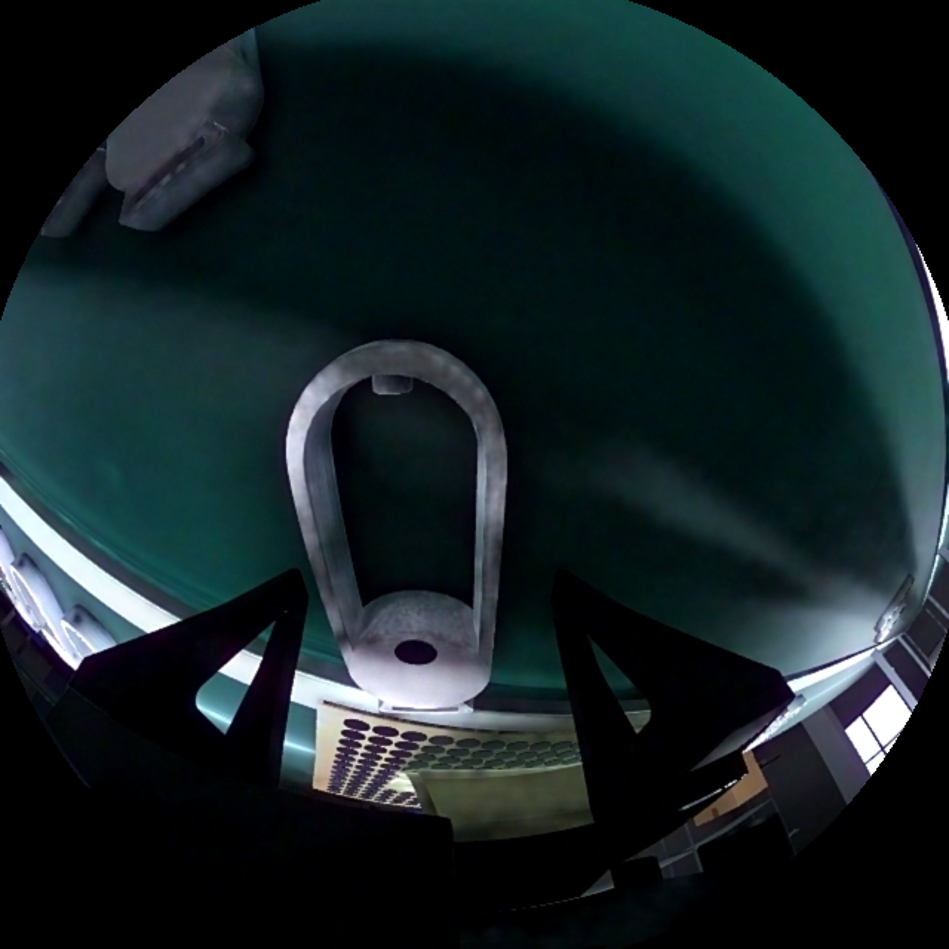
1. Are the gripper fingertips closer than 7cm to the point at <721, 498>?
No.
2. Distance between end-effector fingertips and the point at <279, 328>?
I estimate 8.9cm.
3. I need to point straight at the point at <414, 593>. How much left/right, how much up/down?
0.5cm to the left and 0.8cm down, roughly.
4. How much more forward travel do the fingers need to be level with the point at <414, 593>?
0.6cm from the fingertips.
